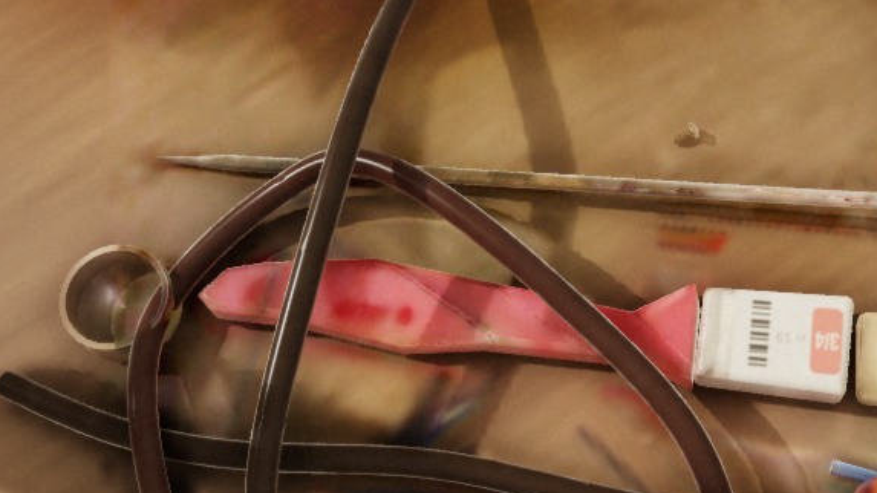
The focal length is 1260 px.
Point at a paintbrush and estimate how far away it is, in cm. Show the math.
Pixel: (807, 325)
Opposite edges: (715, 387), (723, 289)
Apparent size = sqrt((723 - 715)^2 + (387 - 289)^2) = 98 px
Real size: about 2.2 cm
Depth = focal length * real size / apparent size = 1260 * 2.2 / 98 = 28.3 cm
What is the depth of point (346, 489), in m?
0.28
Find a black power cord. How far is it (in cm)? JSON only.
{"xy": [257, 452], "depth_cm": 25.7}
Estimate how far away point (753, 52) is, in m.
0.30
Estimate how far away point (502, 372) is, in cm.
28.6
